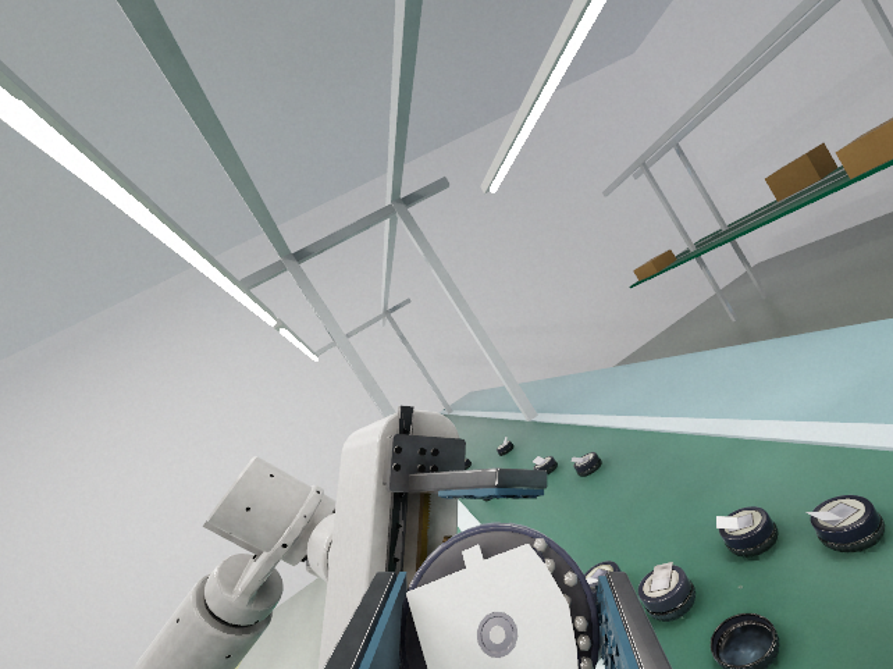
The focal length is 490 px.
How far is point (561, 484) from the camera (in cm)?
100.1
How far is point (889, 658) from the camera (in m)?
0.337
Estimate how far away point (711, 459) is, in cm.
73.5
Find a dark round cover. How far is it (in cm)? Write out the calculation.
Location: (751, 646)
Edge pixels: (710, 644), (779, 644)
Size in the image = 779 - 710 = 69 px
Actual size: about 5.6 cm
Depth = focal length * actual size / size in the image = 490 * 5.6 / 69 = 39.8 cm
